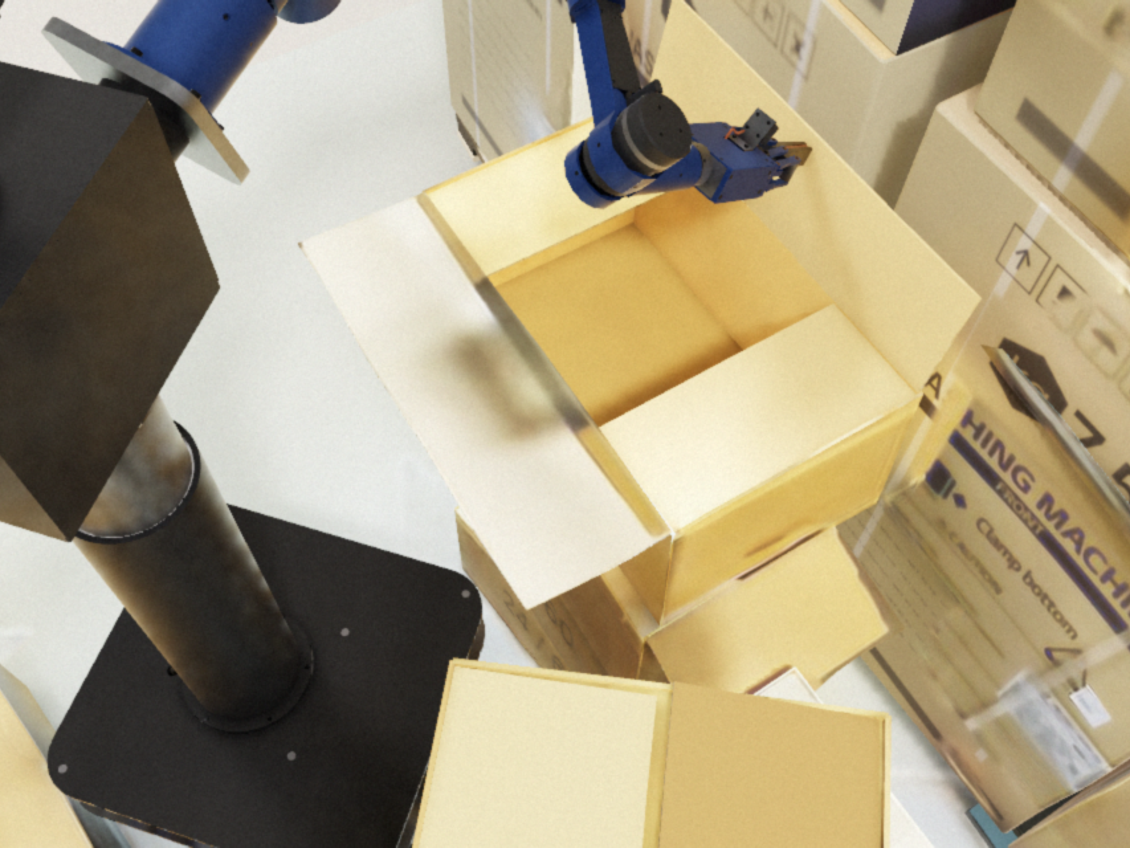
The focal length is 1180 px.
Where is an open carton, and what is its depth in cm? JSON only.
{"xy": [600, 402], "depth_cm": 156.5}
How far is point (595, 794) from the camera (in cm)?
79.1
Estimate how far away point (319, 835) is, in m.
1.617
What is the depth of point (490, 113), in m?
2.442
